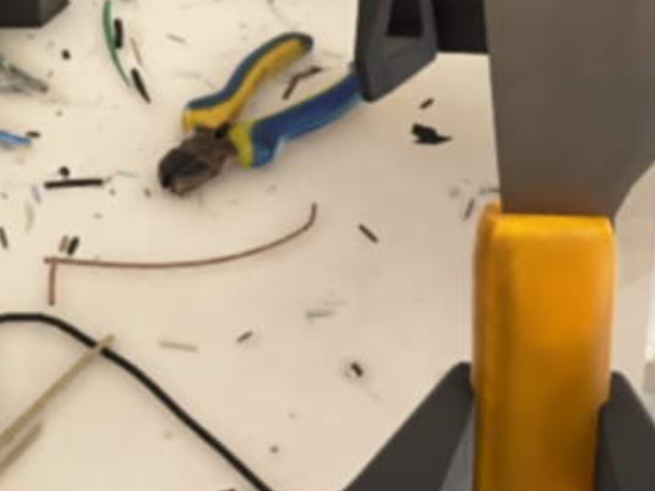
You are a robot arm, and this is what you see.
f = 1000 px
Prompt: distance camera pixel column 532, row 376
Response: 9.5 cm, roughly.

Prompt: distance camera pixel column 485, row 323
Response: 9.5 cm, roughly.

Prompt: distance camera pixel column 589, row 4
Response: 8.3 cm, roughly.

